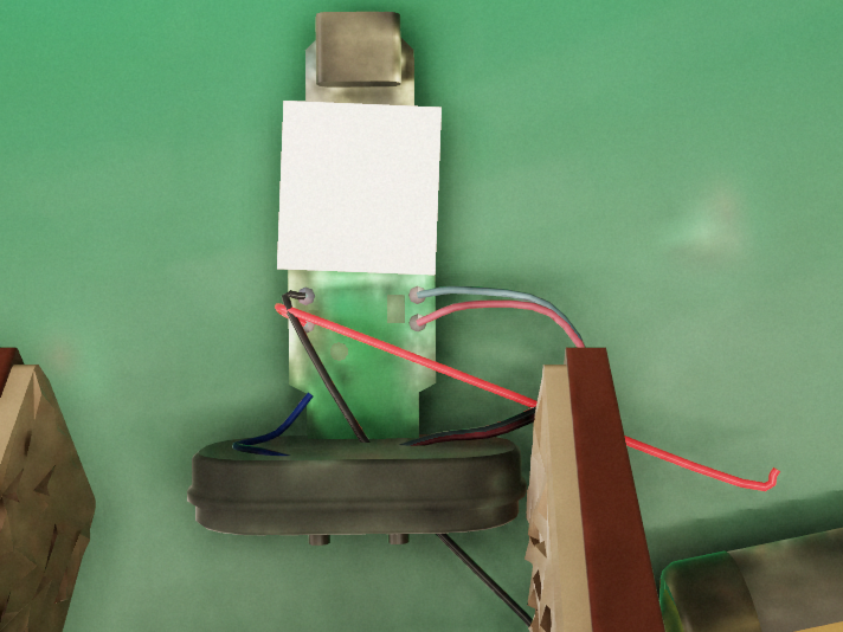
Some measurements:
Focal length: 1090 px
<question>L/R offset to the white paper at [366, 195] from the tips?</question>
<answer>I'd say 0.005m to the right.</answer>
<question>distance camera the green circuit board at [353, 322]</question>
<answer>Depth: 0.118m.</answer>
<question>Is the gripper to the left of the spot at [752, 250] in the image?</question>
<answer>yes</answer>
<question>Which way is the spot at [606, 131], left or right of the gripper jaws?</question>
<answer>Looks like right.</answer>
<question>Compute the distance between the fingertips and the spot at [352, 14].</question>
<answer>Around 0.044m to the spot at [352, 14].</answer>
